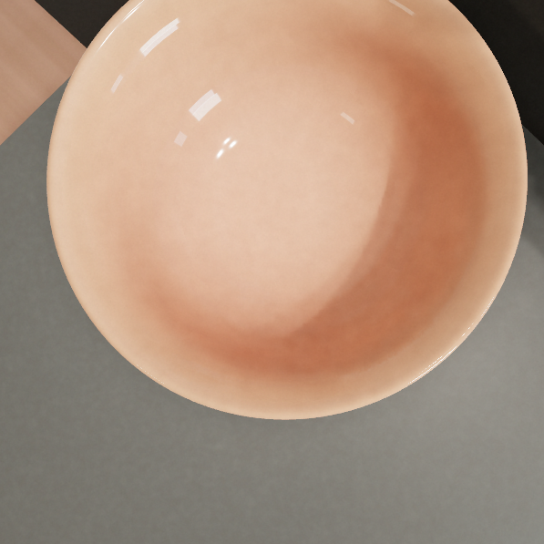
Which is the far one, pixel <32, 405> or the orange bowl at <351, 178>?
A) the orange bowl at <351, 178>
B) pixel <32, 405>
-> B
Estimate how far from the lens pixel <386, 432> is.
A) 177 millimeters
B) 58 millimeters
C) 307 millimeters
D) 101 millimeters
-> D
From where this photo was taken, how far away is pixel <345, 503>?
A) 67 millimeters
B) 106 millimeters
C) 166 millimeters
-> B
I need the actual distance from the orange bowl at <351, 178> to pixel <279, 487>, not the on-screen one.
A) 30 millimeters
B) 60 millimeters
C) 121 millimeters
-> C
Estimate the distance between the camera and pixel <227, 206>.
A) 90 millimeters
B) 191 millimeters
-> A
What's the range from the camera to pixel <279, 487>?
A) 108 millimeters
B) 177 millimeters
-> A
Find the distance between pixel <123, 411> and the camera.
A) 189 millimeters
B) 320 millimeters
C) 112 millimeters
-> C
Along the viewing direction, how far away is pixel <385, 497>?
A) 104 millimeters
B) 57 millimeters
C) 188 millimeters
D) 340 millimeters
-> A
